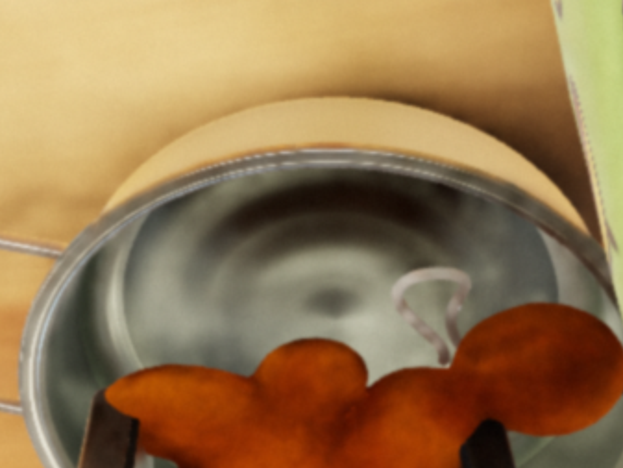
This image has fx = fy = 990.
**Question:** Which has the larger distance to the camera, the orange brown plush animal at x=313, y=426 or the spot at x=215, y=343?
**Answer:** It's the spot at x=215, y=343.

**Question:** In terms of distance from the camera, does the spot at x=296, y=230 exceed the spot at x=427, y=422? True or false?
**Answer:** true

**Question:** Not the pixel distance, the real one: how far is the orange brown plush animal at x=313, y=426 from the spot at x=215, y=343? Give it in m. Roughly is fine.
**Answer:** Best guess: 0.05 m.

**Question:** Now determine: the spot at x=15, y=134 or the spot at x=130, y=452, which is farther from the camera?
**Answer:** The more distant is the spot at x=15, y=134.

